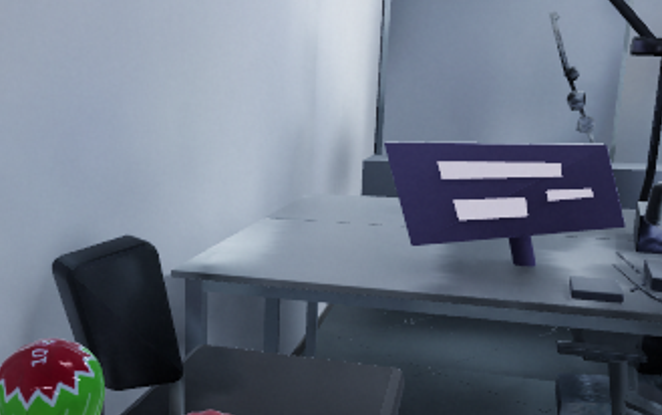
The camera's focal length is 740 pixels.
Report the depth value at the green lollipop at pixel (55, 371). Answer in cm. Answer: 16.1 cm
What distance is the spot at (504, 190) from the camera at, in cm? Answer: 184.2 cm
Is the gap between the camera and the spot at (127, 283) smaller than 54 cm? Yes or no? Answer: No
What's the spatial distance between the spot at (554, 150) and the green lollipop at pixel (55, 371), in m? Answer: 1.751 m
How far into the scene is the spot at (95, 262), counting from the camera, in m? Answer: 0.974 m
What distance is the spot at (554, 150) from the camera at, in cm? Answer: 181.3 cm
